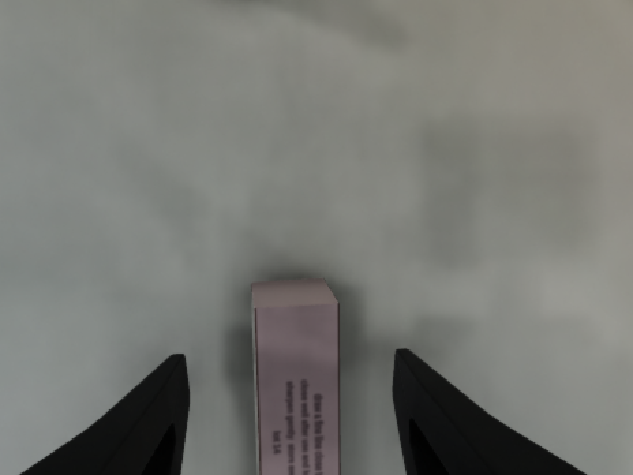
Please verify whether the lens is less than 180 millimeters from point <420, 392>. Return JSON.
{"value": true}
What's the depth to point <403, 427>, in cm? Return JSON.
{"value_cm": 10.9}
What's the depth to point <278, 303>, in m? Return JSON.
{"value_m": 0.116}
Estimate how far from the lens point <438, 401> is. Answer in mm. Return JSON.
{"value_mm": 85}
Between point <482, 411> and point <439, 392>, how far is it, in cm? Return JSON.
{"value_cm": 0.9}
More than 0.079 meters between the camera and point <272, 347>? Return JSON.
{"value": true}
